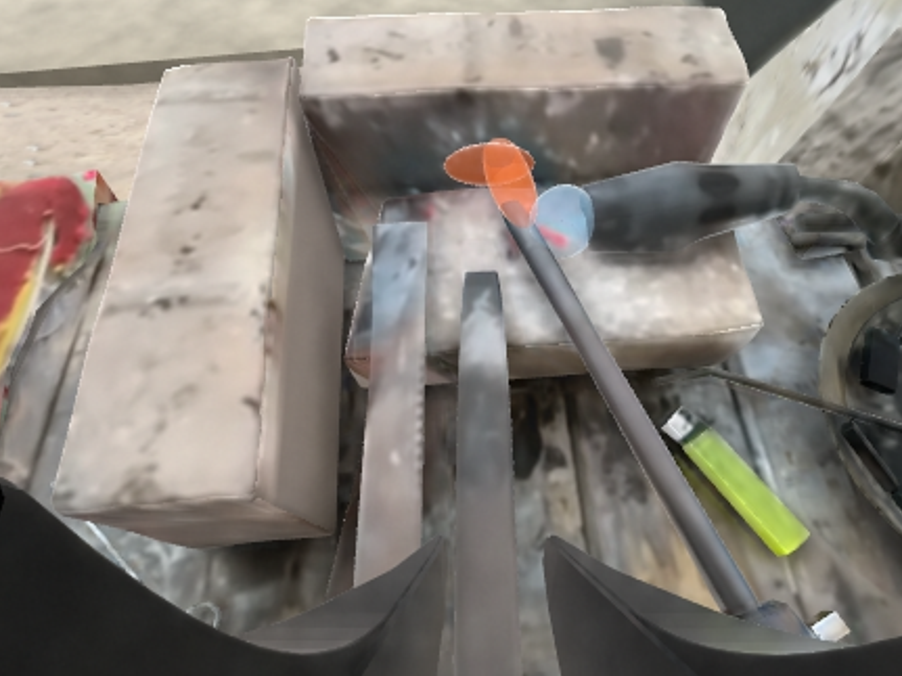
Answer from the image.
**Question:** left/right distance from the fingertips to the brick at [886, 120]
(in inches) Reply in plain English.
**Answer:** 8.0 inches to the right to line up with the brick at [886, 120].

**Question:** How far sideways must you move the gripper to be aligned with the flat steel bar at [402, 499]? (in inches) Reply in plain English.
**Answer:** For the flat steel bar at [402, 499]: 1.3 inches to the left.

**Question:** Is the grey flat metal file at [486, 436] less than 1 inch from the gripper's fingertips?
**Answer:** no

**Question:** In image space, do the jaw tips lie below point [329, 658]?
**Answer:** No.

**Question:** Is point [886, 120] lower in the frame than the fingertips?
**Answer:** No.

